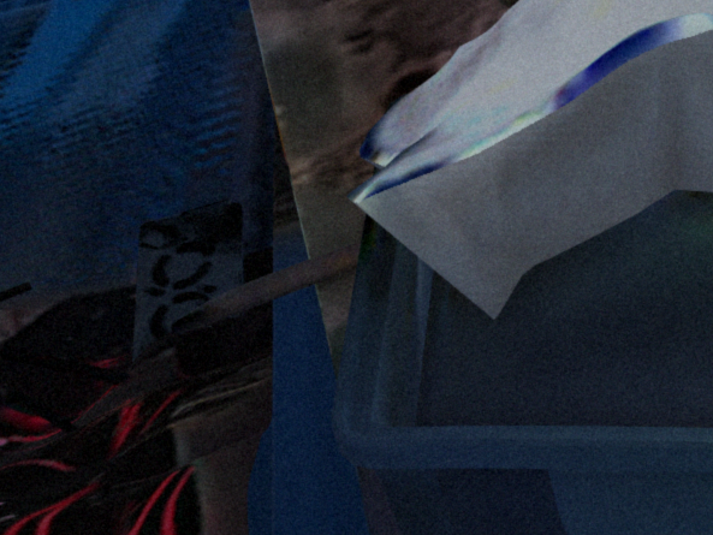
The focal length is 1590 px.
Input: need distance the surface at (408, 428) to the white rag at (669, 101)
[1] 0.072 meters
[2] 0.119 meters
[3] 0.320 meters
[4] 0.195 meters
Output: 1
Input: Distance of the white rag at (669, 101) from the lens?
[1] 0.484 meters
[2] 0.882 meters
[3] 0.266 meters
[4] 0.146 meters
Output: 3
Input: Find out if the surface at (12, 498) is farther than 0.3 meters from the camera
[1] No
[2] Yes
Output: 2
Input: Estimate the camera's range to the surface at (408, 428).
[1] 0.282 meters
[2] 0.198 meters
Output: 1
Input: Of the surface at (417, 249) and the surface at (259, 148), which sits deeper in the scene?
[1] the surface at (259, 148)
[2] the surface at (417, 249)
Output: 1
